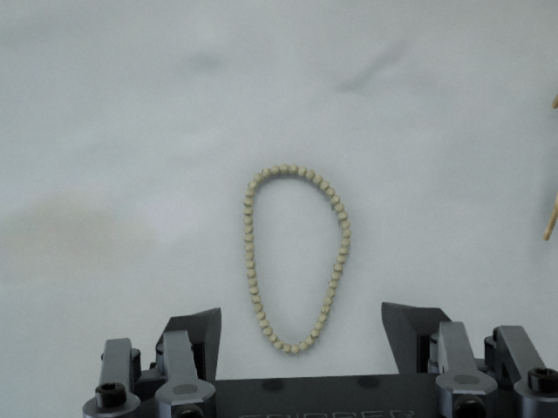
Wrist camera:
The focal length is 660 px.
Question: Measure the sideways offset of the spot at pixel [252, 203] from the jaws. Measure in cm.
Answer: left by 1.8

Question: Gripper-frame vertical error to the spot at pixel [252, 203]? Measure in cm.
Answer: up by 3.5

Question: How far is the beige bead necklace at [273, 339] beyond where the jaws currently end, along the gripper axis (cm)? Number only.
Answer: 2.0

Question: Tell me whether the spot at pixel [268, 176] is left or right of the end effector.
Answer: left

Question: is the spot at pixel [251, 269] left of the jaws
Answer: yes

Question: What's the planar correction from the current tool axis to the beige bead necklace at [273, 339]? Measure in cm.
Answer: left by 1.0; down by 1.8

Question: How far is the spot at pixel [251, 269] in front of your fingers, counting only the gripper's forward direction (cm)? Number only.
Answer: 2.1

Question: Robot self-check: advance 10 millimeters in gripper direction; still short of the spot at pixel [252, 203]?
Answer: yes

